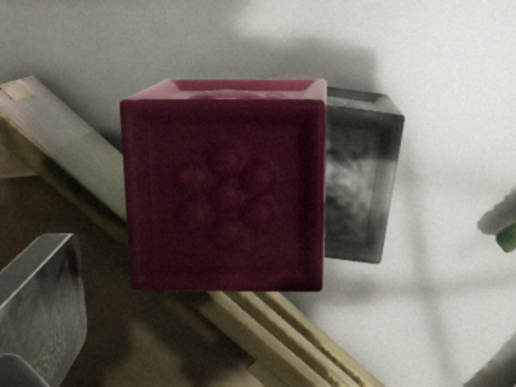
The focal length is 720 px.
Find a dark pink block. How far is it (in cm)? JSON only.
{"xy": [231, 201], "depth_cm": 19.5}
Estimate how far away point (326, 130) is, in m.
0.246
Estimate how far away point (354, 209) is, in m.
0.253
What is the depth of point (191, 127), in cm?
19.2
